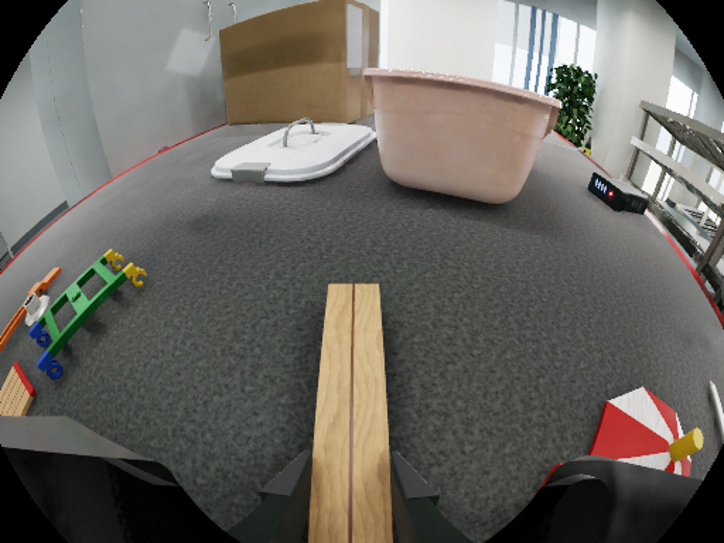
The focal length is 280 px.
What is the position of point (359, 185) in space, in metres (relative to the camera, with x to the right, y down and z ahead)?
(-0.003, -0.107, 0.335)

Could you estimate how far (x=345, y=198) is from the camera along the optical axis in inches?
12.10

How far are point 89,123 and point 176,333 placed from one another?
0.877 metres

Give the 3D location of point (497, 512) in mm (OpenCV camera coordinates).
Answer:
(64, 114, 84)

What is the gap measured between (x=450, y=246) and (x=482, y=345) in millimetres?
105

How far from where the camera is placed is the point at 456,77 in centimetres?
19.6

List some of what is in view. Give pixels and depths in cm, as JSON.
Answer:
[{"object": "pink plastic box", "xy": [451, 129], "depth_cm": 24.3}, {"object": "white lid", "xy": [286, 156], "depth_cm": 37.1}]

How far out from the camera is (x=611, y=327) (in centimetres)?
16.1

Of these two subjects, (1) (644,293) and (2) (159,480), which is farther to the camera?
(1) (644,293)

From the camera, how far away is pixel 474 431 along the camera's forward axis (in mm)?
119

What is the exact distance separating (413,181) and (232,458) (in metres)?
0.310

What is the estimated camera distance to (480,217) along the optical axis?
282 mm

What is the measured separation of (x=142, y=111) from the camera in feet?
1.863

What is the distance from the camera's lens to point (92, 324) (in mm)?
159

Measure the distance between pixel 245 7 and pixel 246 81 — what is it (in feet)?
1.970

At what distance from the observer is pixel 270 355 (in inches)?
6.12

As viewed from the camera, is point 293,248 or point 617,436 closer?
point 617,436

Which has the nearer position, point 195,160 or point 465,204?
point 465,204
